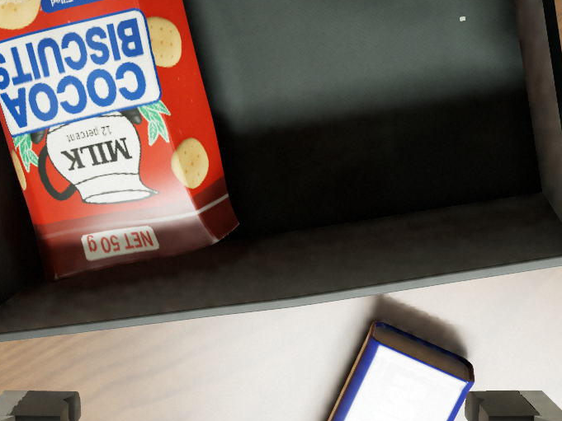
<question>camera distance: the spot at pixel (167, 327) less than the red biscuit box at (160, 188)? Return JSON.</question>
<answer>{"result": false}</answer>
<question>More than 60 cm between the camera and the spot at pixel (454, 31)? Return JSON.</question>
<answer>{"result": false}</answer>
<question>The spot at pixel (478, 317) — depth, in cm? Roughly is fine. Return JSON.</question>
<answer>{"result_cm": 32}</answer>
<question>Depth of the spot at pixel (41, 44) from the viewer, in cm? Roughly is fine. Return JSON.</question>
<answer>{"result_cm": 27}</answer>
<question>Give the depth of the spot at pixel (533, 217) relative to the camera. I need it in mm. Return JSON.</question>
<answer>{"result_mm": 270}</answer>
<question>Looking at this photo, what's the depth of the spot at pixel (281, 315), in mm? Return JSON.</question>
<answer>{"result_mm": 331}</answer>
